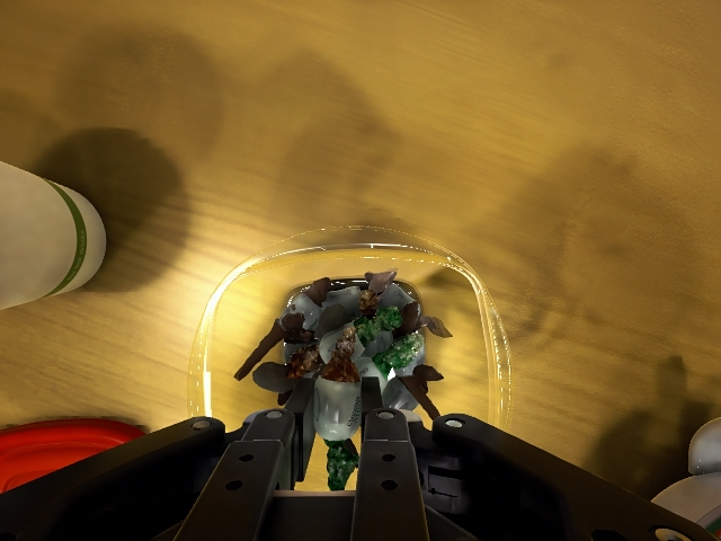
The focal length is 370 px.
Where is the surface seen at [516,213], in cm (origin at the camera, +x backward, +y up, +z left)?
(-20.6, 3.2, -8.8)

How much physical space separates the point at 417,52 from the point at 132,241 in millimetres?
189

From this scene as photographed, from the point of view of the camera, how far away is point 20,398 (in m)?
0.204

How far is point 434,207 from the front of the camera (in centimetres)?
20.5

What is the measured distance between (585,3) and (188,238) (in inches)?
10.05

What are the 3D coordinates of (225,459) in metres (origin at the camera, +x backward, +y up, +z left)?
(-0.074, -0.038, 0.027)

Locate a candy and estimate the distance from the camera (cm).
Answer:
(345, 409), 13.7 cm

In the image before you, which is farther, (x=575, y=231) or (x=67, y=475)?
(x=575, y=231)

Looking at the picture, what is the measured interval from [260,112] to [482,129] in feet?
0.404

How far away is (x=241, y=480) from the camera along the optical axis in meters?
0.067

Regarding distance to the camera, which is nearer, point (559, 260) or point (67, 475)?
point (67, 475)

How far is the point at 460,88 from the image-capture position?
0.203 m

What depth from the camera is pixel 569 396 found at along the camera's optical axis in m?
0.210

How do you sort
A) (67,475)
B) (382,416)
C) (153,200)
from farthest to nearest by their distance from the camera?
(153,200)
(382,416)
(67,475)

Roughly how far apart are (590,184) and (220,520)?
0.230 m

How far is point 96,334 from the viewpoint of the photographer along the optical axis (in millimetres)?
203

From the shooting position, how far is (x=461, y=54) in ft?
0.664

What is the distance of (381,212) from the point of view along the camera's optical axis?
0.671ft

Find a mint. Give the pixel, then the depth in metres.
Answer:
(317, 294), 0.181 metres
